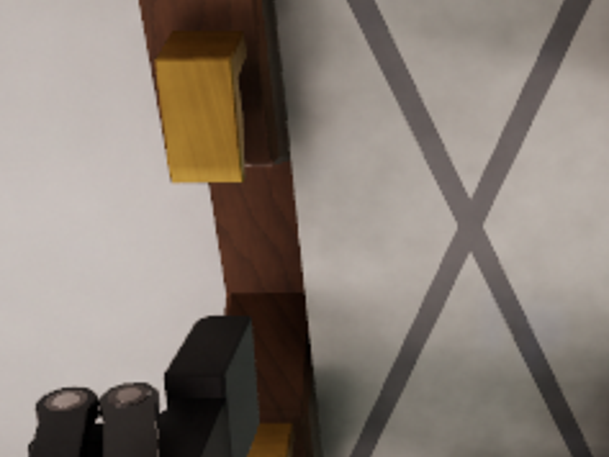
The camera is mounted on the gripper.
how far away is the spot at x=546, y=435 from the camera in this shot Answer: 191 mm
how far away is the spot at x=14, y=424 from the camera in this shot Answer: 304 mm
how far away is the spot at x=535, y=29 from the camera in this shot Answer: 148 mm
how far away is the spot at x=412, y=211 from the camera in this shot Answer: 168 mm
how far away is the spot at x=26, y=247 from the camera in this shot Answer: 270 mm
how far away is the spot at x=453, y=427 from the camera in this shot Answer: 193 mm
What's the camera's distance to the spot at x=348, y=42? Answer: 153 mm
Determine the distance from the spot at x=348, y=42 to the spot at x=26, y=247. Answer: 142 mm
